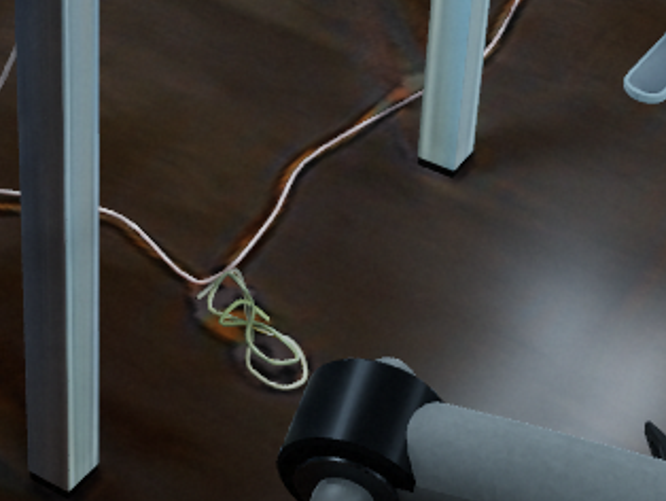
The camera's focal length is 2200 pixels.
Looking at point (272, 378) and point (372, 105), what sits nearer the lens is point (272, 378).
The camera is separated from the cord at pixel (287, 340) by 2.31 m.
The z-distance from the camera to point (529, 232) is 2.51 m.
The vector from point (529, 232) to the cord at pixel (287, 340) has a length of 0.36 m.
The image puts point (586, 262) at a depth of 2.48 m.
